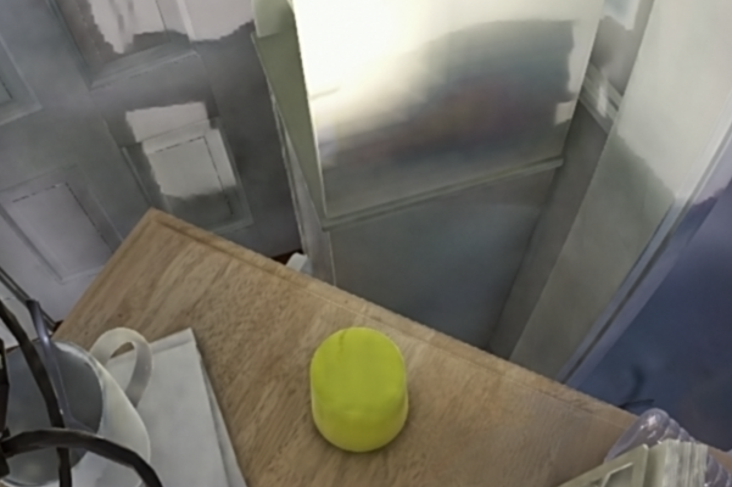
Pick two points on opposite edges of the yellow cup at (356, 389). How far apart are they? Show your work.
Actual size ≈ 6.3 cm
Edges: (310, 389), (406, 389)
Size in pixels = 406 - 310 = 96 px
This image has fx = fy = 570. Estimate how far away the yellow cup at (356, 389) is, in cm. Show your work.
Distance from the camera = focal length * actual size / size in pixels = 570 * 6.3 / 96 = 37.4 cm
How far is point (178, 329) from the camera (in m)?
0.470
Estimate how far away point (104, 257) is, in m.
1.392
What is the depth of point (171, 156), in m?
1.190
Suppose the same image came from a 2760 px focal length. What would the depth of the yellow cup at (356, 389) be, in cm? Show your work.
Distance from the camera = focal length * actual size / size in pixels = 2760 * 6.3 / 96 = 181.1 cm
